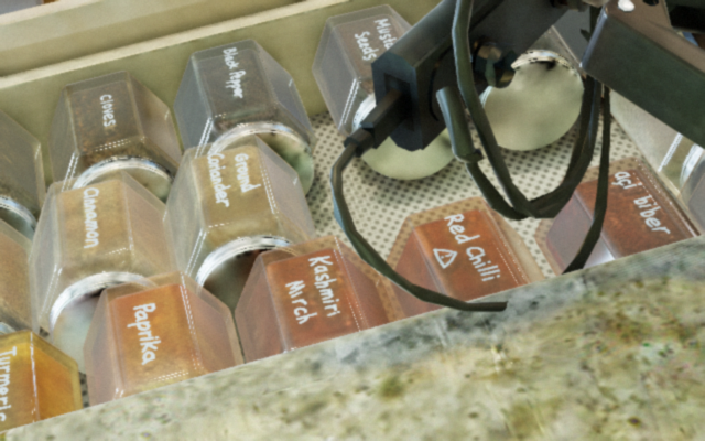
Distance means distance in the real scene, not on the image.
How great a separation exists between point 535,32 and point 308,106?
0.341 m

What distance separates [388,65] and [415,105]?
0.018 meters

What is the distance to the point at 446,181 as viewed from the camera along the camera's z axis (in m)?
0.857

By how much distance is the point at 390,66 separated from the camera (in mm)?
545

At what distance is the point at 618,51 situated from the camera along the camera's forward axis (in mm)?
471

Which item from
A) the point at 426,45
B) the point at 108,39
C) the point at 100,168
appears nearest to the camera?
the point at 426,45

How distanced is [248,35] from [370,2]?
0.078 m

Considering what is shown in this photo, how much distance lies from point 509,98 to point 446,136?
0.042 meters

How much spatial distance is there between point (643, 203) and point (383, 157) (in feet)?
0.611

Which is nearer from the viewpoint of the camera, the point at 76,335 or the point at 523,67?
the point at 76,335

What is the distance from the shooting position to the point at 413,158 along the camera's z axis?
847mm

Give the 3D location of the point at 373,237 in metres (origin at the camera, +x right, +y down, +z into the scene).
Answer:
(0.012, 0.010, 0.826)

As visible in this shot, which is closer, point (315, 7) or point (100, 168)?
point (100, 168)

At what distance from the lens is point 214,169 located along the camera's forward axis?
0.781 metres

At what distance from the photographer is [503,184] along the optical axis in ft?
1.712

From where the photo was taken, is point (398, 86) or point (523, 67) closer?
point (398, 86)

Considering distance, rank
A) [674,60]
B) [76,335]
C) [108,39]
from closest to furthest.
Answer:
[674,60]
[76,335]
[108,39]

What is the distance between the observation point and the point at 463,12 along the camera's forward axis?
0.495 m

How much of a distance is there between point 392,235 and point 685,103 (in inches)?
14.61

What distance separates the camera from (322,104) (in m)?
0.929

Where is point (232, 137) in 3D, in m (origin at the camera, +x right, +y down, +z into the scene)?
(-0.067, -0.046, 0.810)

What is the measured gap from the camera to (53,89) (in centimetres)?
87.7

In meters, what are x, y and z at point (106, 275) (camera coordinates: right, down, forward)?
(-0.124, 0.027, 0.727)
